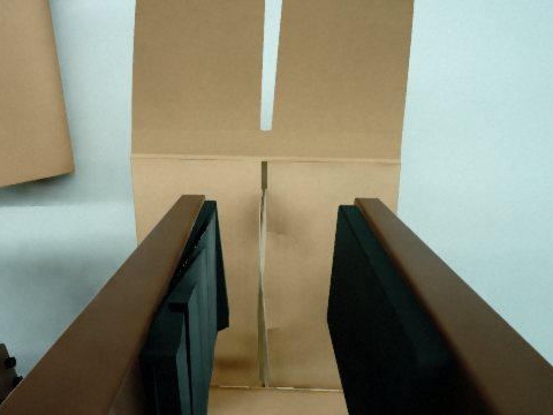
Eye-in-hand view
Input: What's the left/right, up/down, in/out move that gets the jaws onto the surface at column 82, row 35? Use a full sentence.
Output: The move that takes the tool tip to the surface at column 82, row 35, in its own frame, is 10.3cm to the left, 4.8cm up and 15.4cm forward.
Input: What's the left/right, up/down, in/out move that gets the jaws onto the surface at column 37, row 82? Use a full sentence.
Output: The move that takes the tool tip to the surface at column 37, row 82, in its own frame, is 11.6cm to the left, 2.6cm up and 12.6cm forward.
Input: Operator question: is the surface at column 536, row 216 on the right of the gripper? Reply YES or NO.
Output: YES
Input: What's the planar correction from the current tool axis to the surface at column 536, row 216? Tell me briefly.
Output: Move the gripper 15.5cm to the right and 4.8cm down.
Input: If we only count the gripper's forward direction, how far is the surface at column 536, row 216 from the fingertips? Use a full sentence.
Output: Along the gripper's pointing direction, the surface at column 536, row 216 lies ahead of the fingertips by 13.6cm.
